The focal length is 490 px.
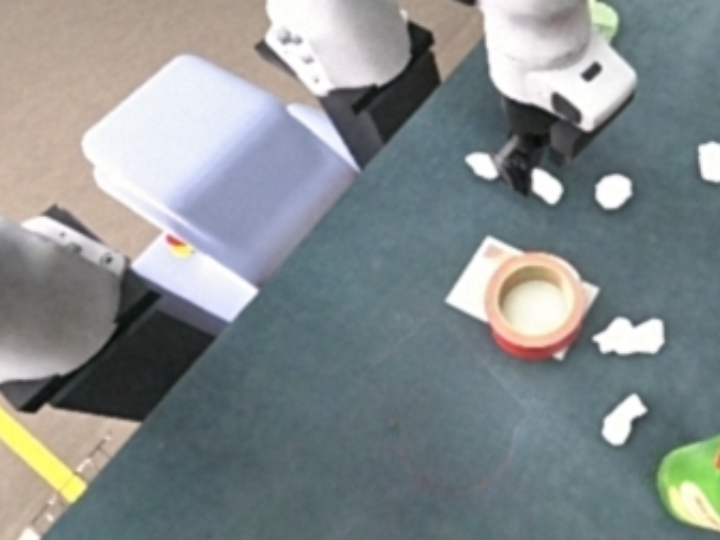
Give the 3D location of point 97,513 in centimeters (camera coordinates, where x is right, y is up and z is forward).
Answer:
(-22.6, -24.4, 60.4)

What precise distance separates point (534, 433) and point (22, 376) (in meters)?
0.55

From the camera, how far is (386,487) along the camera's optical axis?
499mm

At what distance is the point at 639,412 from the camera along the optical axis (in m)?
0.41

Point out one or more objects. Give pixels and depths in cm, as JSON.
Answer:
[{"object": "red tape roll", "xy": [532, 266], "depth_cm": 49.1}]

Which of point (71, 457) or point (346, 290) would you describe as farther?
point (71, 457)

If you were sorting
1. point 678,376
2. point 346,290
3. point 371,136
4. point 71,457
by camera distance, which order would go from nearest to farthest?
point 678,376 → point 346,290 → point 371,136 → point 71,457

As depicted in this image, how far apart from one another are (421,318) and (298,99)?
1.42m

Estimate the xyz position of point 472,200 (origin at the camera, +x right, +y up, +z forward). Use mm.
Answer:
(156, 87, 601)

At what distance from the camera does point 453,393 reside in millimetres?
511

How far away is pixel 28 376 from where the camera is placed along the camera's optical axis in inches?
26.59

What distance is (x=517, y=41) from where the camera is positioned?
0.36 meters

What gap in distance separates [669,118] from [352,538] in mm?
616

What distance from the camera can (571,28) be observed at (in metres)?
0.34

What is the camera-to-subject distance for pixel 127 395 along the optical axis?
29.21 inches

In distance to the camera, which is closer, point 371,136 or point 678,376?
point 678,376

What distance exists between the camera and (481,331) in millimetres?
527

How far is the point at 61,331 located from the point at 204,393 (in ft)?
0.50
